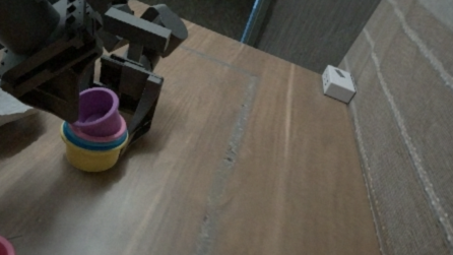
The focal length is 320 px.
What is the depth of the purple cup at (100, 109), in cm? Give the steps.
Real size ≈ 6.5 cm
Edge pixels: (92, 136), (107, 88)
Size in pixels = √((107 − 92)² + (136 − 88)²) = 50 px
Distance from the camera = focal length × real size / size in pixels = 320 × 6.5 / 50 = 41.6 cm
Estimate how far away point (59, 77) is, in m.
0.324
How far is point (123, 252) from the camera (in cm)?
36.0
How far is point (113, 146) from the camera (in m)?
0.413
